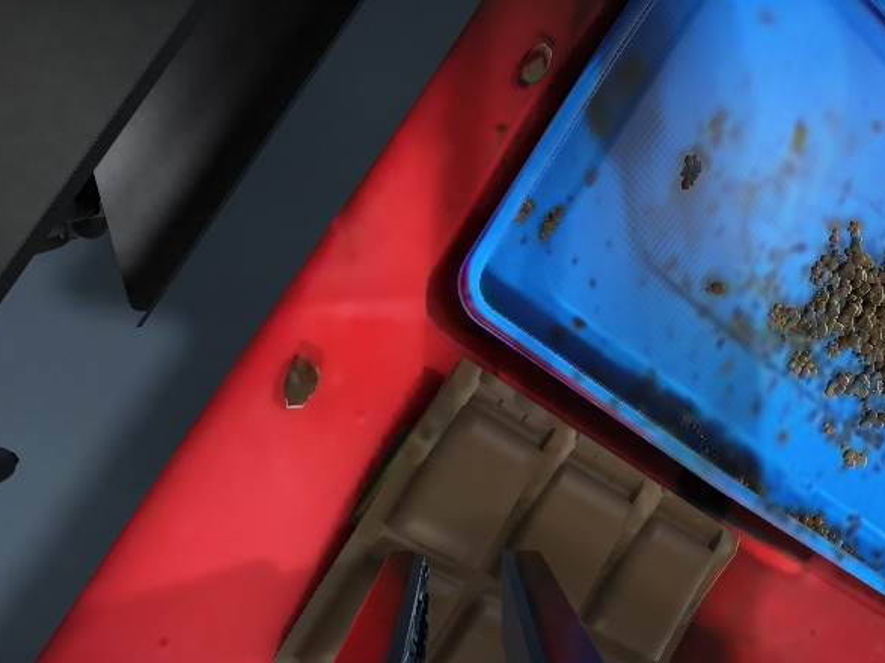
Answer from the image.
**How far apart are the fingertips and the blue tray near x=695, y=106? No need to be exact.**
The blue tray near x=695, y=106 is 0.15 metres away.

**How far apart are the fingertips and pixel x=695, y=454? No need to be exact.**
Pixel x=695, y=454 is 0.09 metres away.

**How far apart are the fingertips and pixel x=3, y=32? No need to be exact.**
Pixel x=3, y=32 is 0.20 metres away.

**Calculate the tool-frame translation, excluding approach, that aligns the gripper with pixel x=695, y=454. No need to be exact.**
Move 0.07 metres right and 0.03 metres up.

